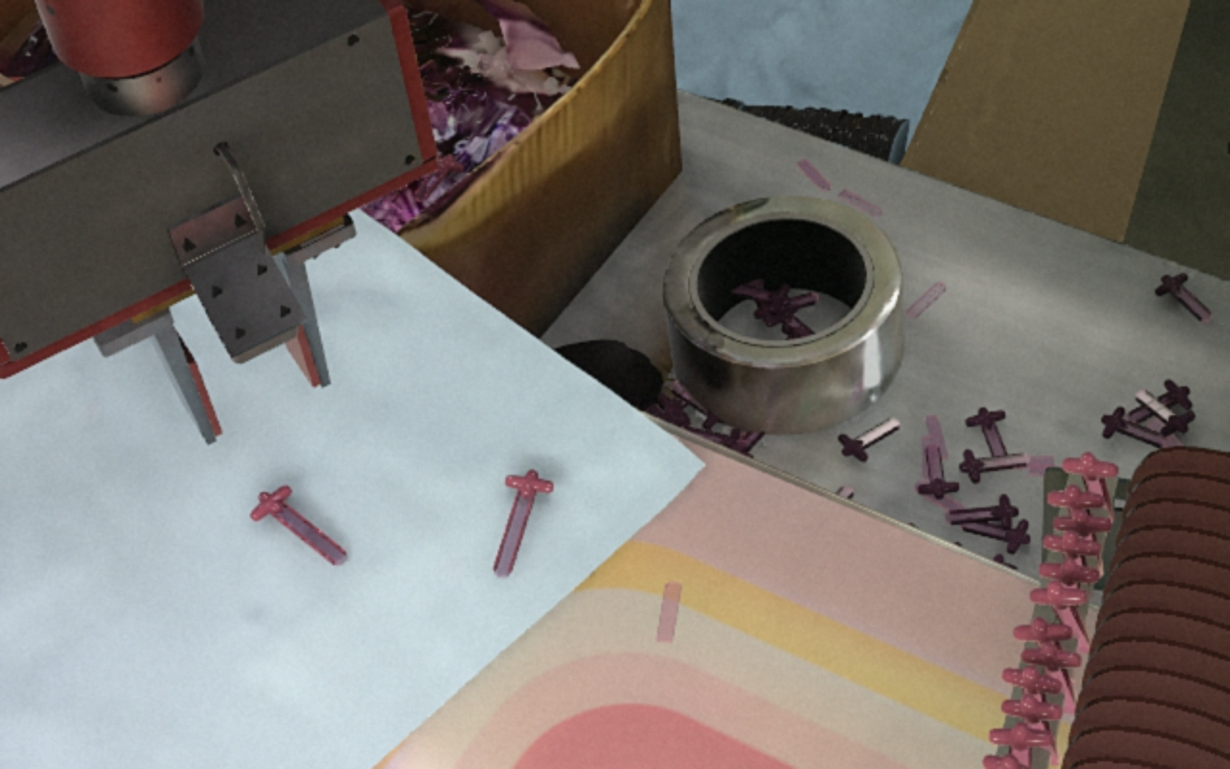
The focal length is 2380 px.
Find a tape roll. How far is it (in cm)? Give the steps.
Location: (779, 235)
Endpoints: (667, 320), (903, 311)
Apparent span = √((903 - 667)² + (320 - 311)²) = 236 px
Actual span ≈ 10.4 cm
Depth = focal length × actual span / apparent span = 2380 × 10.4 / 236 = 104.9 cm
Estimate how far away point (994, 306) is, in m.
1.10
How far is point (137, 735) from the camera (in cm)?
80.7
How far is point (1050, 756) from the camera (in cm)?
69.7
